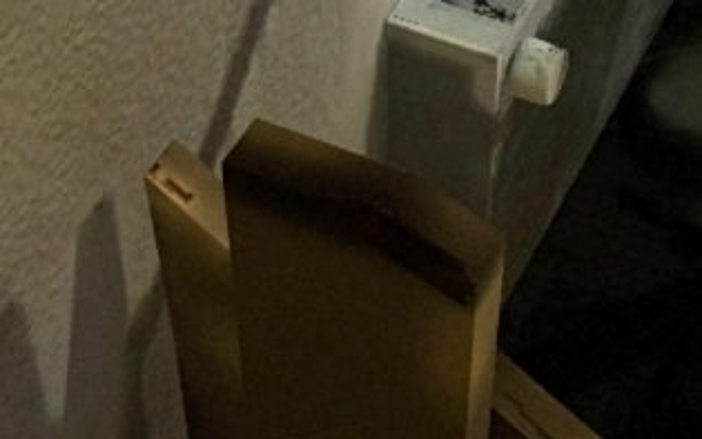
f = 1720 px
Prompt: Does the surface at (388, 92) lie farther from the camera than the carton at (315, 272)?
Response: yes

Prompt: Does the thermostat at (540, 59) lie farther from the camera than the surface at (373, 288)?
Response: yes

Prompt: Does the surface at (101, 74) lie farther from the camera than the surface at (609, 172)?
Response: no

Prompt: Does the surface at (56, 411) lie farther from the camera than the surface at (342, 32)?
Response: no

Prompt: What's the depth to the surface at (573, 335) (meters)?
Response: 2.21 m

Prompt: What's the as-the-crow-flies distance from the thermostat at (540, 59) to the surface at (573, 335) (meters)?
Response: 0.62 m

